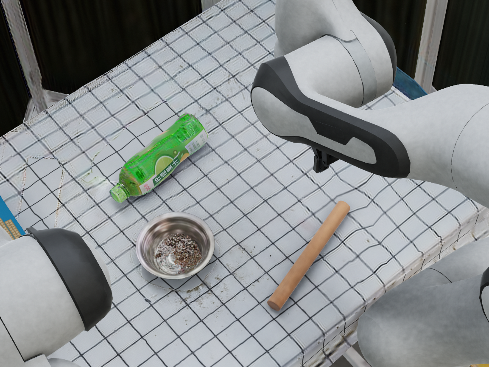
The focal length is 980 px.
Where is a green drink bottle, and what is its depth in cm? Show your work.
Position in the image: (162, 162)
Edge pixels: (150, 141), (174, 169)
Span in the image = √((174 - 150)² + (169 - 141)²) = 37 px
Actual span ≈ 6.6 cm
Distance from the camera = focal length · actual span / span in the image = 980 · 6.6 / 37 = 174.8 cm
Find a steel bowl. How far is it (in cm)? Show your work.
Position in the image: (147, 236)
Edge pixels: (135, 245), (215, 245)
Span in the image = 215 - 135 = 80 px
Actual span ≈ 13.5 cm
Distance from the camera = focal length · actual span / span in the image = 980 · 13.5 / 80 = 165.4 cm
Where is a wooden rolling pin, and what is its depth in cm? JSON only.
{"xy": [306, 261], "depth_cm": 168.5}
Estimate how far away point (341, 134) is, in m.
1.060
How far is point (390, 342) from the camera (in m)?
1.199
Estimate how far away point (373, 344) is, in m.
1.213
